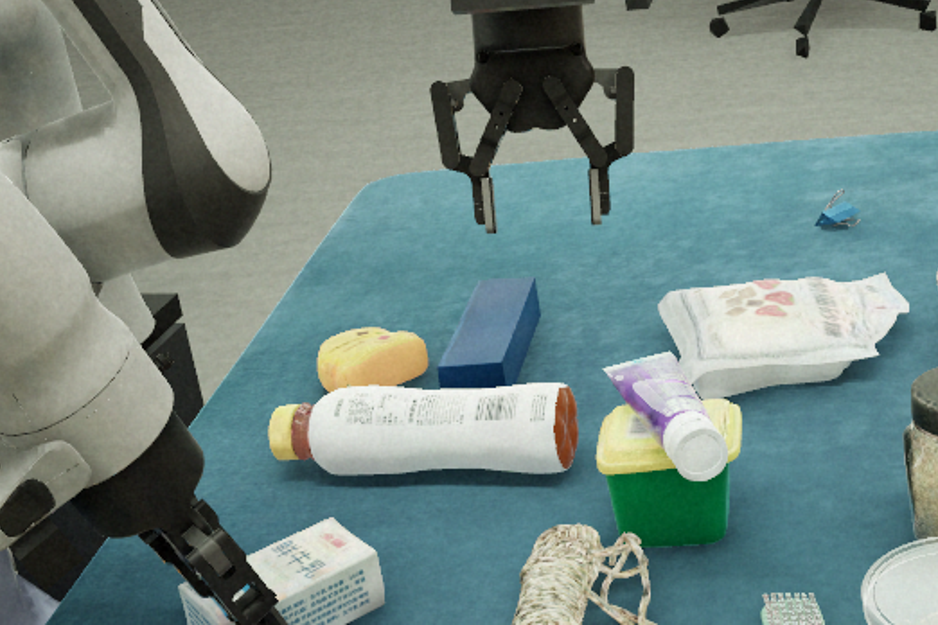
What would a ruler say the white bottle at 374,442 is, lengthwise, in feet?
Roughly 0.7 feet.
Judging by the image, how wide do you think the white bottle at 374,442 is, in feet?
I'd say 0.2 feet.
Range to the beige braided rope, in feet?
Looks like 3.3 feet.
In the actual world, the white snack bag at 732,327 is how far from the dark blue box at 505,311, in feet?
It comes to 0.7 feet.
